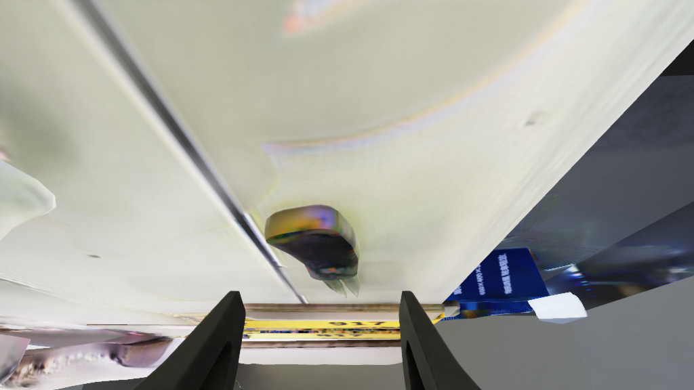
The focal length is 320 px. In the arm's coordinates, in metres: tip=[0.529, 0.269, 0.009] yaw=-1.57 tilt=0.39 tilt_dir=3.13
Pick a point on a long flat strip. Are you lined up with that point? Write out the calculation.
Long flat strip: at (312, 315)
Where the gripper would land: (323, 250)
Offset right in the image: about -0.017 m
Offset up in the image: about -0.151 m
Image right, in the arm's axes = (cos(yaw), sin(yaw)) = (cos(-1.57), sin(-1.57)) = (0.001, -1.000)
Image up, in the arm's axes = (-sin(yaw), cos(yaw)) = (1.000, 0.001)
Move = offset right * image right + offset up * image up = -0.017 * (0.001, -1.000) + (-0.151) * (1.000, 0.001) = (-0.151, 0.017) m
Target = tip + move = (0.529, 0.269) + (-0.151, 0.017) = (0.378, 0.286) m
Length of the move = sqrt((-0.151)^2 + 0.017^2) = 0.152 m
Lined up (within 0.02 m)? 0.152 >= 0.02, so no
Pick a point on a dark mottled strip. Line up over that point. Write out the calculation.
Dark mottled strip: at (315, 331)
Where the gripper would land: (323, 250)
Offset right in the image: about -0.023 m
Offset up in the image: about -0.252 m
Image right, in the arm's axes = (cos(yaw), sin(yaw)) = (cos(-1.57), sin(-1.57)) = (0.001, -1.000)
Image up, in the arm's axes = (-sin(yaw), cos(yaw)) = (1.000, 0.001)
Move = offset right * image right + offset up * image up = -0.023 * (0.001, -1.000) + (-0.252) * (1.000, 0.001) = (-0.252, 0.023) m
Target = tip + move = (0.529, 0.269) + (-0.252, 0.023) = (0.277, 0.292) m
Length of the move = sqrt((-0.252)^2 + 0.023^2) = 0.253 m
Lined up to begin with (within 0.02 m)? 0.253 >= 0.02, so no
